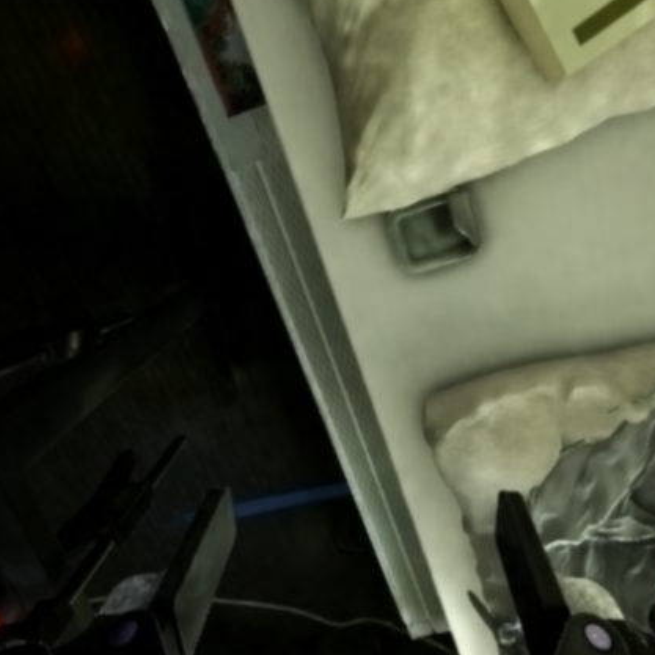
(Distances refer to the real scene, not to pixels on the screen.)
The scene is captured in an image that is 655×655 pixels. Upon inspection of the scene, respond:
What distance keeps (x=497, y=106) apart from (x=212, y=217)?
93.9cm

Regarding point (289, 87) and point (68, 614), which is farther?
point (68, 614)

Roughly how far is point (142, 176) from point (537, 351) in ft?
3.305

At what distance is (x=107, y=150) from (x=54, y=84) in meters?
0.167

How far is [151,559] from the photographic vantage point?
4.989 feet

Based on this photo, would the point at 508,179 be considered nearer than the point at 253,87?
Yes

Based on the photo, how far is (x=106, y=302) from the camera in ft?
3.751

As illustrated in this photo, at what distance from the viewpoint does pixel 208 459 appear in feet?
4.336

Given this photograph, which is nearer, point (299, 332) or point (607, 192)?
point (607, 192)

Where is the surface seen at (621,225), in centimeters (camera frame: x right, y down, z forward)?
(18.4, -6.4, 22.6)

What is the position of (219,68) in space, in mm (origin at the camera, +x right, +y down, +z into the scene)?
(-105, -264, 399)

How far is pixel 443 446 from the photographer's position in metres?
0.247

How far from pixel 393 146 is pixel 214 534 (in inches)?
6.12

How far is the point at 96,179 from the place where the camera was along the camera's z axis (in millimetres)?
1012

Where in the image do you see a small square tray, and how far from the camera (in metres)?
(423, 230), 0.240 metres

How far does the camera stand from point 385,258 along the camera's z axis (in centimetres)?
25.3

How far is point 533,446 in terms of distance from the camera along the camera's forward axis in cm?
23.4

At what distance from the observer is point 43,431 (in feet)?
1.808
